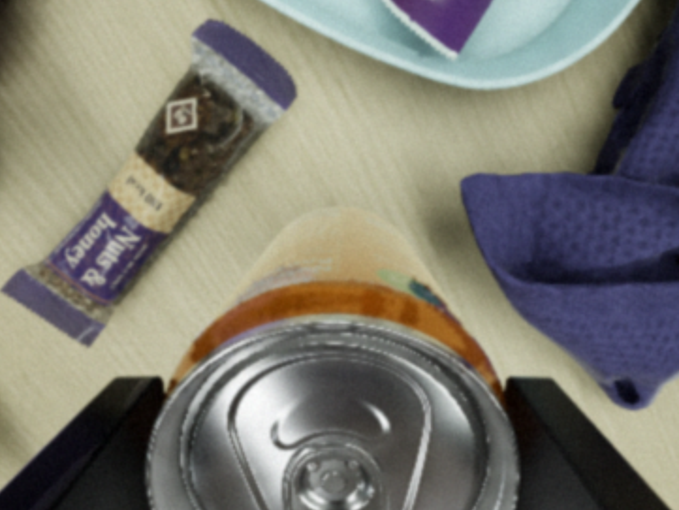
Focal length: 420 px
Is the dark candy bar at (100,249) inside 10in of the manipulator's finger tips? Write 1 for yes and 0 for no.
1
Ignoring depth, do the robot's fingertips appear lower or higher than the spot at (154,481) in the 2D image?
higher
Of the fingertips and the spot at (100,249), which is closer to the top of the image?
the spot at (100,249)
